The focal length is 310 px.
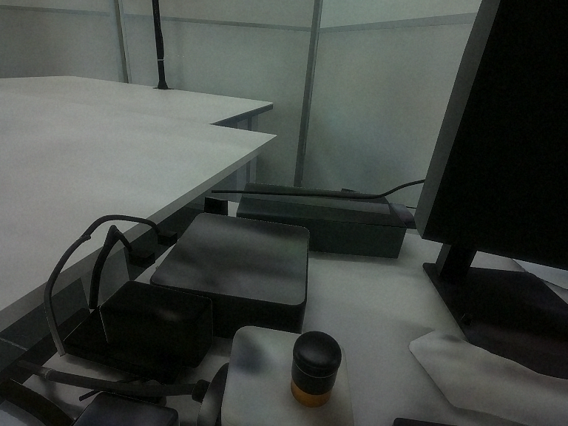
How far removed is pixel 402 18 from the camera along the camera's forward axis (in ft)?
2.67

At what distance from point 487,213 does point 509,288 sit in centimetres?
22.7

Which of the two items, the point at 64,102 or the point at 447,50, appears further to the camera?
the point at 64,102

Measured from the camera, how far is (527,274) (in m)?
0.42

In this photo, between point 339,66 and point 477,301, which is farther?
point 339,66

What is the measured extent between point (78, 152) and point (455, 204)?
2.184 feet

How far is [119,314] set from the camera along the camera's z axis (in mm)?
247

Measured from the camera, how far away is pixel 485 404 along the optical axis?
246 millimetres

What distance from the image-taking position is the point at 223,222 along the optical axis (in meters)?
0.38

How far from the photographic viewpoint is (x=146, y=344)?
0.849 feet

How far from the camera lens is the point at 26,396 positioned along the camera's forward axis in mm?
223

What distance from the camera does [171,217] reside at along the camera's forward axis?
1947 millimetres

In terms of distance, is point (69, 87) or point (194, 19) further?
point (194, 19)

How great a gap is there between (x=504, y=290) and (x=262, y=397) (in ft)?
1.12

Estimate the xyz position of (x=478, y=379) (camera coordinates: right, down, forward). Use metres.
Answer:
(0.161, 0.138, 0.261)

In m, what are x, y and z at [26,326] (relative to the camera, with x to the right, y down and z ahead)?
(-0.943, 0.415, 1.151)

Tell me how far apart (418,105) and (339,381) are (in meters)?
0.73
